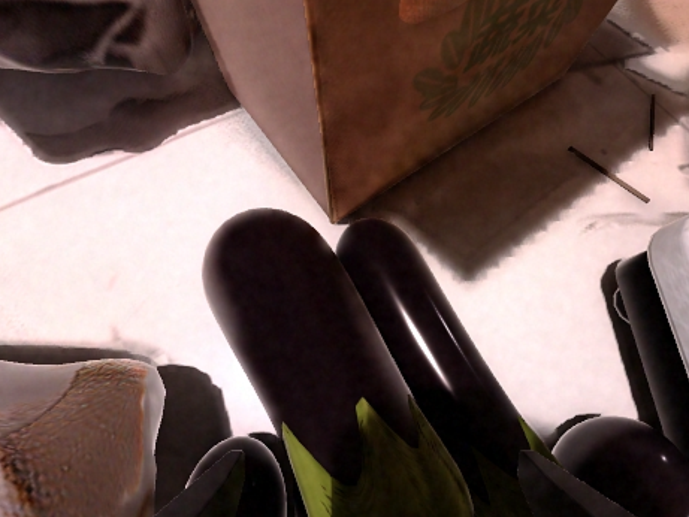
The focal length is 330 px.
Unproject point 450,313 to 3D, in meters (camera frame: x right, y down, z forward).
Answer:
(0.064, 0.032, 0.196)

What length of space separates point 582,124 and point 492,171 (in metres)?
0.107

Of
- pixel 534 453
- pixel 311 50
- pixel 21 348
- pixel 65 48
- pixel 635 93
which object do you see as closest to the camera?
pixel 534 453

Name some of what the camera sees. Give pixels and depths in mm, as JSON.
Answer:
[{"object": "eggplant", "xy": [383, 440], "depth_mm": 112}]

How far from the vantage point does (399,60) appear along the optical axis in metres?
0.161

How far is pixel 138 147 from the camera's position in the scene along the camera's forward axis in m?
0.307

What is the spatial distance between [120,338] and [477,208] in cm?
30.3

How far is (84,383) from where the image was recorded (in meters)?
0.170

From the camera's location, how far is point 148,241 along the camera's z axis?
0.904 ft

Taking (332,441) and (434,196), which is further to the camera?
(434,196)

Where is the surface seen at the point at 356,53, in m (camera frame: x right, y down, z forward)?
(0.005, -0.090, 0.141)

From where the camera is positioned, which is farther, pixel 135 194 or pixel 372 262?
pixel 135 194

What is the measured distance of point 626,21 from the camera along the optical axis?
352 millimetres

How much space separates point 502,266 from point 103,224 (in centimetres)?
33.5

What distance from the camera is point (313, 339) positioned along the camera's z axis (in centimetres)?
14.0

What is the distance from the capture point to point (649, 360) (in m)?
0.209

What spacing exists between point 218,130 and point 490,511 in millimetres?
344

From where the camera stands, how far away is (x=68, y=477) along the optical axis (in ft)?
0.415
